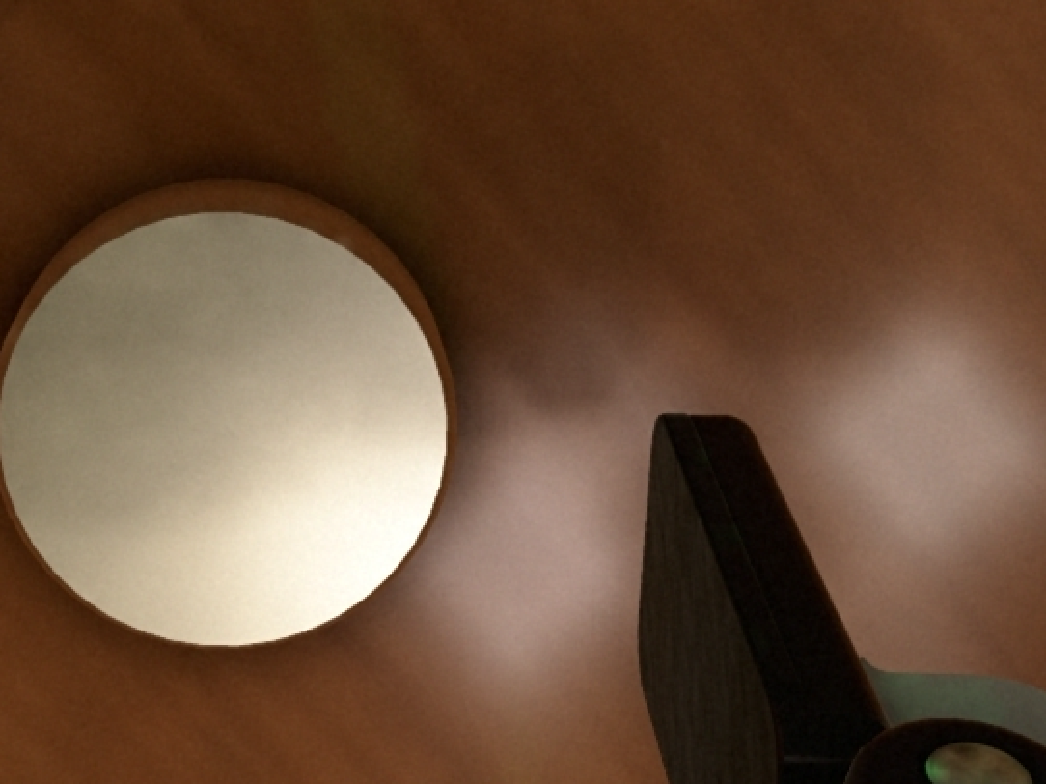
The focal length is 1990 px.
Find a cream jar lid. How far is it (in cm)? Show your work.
Position in the image: (292, 435)
Edges: (121, 626), (331, 205)
Size in the image = √((331 − 121)² + (626 − 205)²) = 470 px
Physical size ≈ 3.8 cm
Distance from the camera = focal length × physical size / size in the image = 1990 × 3.8 / 470 = 16.1 cm
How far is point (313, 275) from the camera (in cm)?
15.8
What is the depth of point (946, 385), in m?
0.171
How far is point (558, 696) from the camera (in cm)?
17.5
